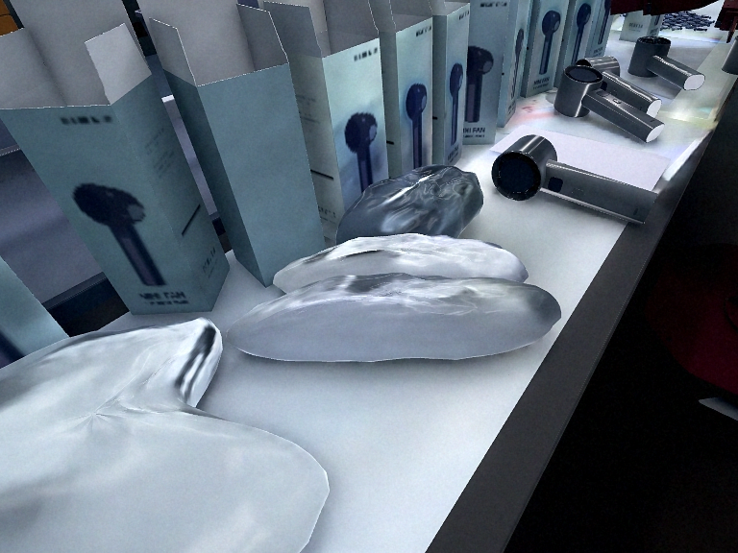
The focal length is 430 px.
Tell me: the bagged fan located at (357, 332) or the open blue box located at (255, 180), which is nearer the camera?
The bagged fan is nearer.
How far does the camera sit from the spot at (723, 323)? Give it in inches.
The camera is 37.2 in from the spot at (723, 323).
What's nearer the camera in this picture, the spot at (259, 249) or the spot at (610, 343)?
The spot at (259, 249) sits closer.
